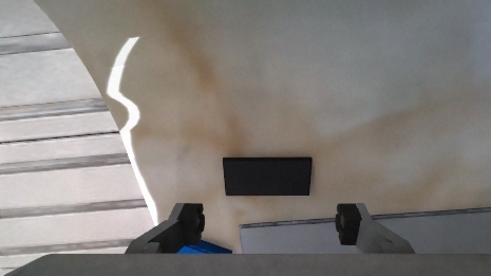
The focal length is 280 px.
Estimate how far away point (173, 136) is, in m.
0.192
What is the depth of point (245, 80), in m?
0.172
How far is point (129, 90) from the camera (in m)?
0.172
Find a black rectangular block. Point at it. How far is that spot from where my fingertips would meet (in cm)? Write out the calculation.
Where the fingertips would meet: at (270, 211), depth ≈ 16.5 cm
Black rectangular block: at (275, 179), depth ≈ 20.3 cm
Ahead = object depth − fingertip depth = 20.3 − 16.5 = 3.8 cm
Right of the fingertips ≈ 0.4 cm
Down from the fingertips ≈ -1.6 cm
Total distance = √(ahead² + right² + down²) = √(3.8² + 0.4² + (-1.6)²) = 4.1 cm
